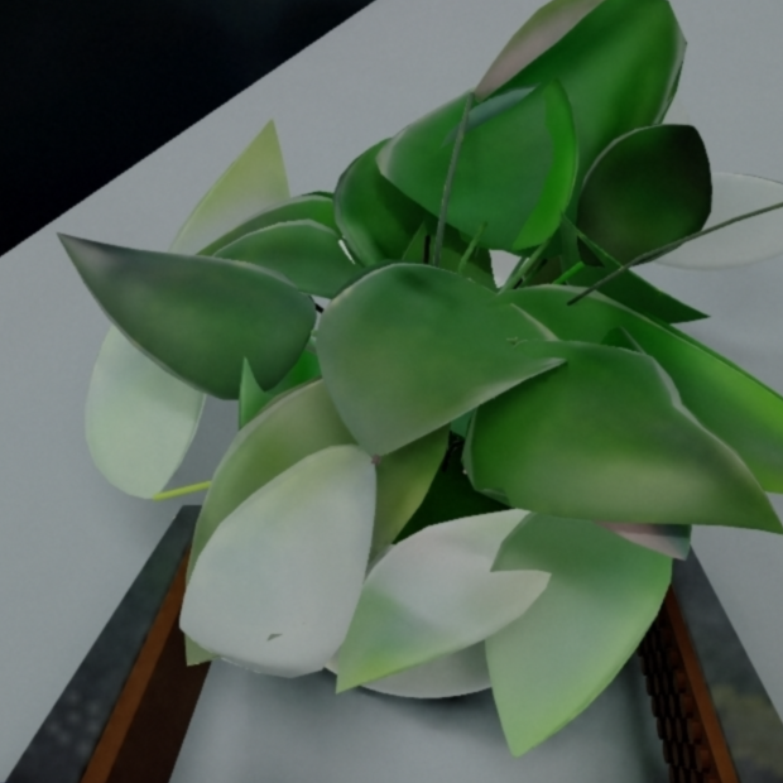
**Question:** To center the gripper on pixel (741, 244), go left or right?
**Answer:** right

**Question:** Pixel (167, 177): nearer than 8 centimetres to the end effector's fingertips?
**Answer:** no

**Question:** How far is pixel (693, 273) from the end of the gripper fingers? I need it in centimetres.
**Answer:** about 12.6 centimetres

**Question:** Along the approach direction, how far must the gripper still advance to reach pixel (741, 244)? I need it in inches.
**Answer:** about 1.4 inches

